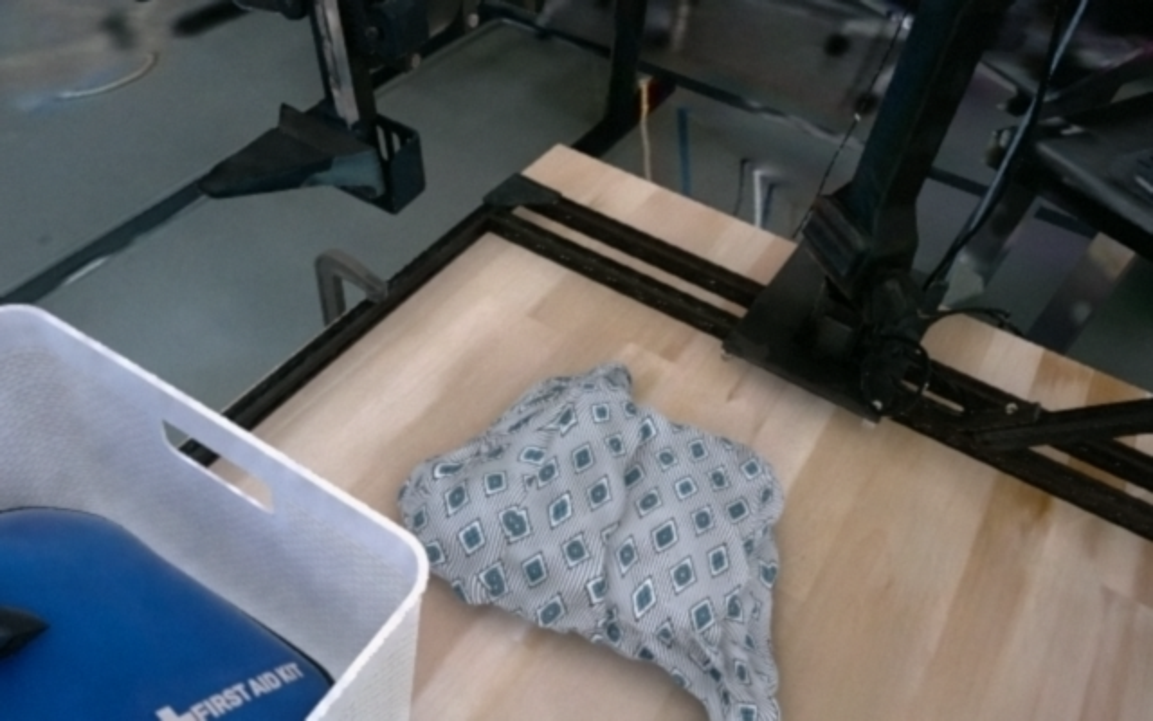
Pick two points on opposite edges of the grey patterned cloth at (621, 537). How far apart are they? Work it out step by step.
True span ≈ 16.5 cm
Edge pixels: (576, 632), (676, 423)
Span in the image = √((676 − 576)² + (632 − 423)²) = 232 px
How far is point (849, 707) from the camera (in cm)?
58.8
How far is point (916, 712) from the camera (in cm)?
58.9
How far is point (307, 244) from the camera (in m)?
2.14
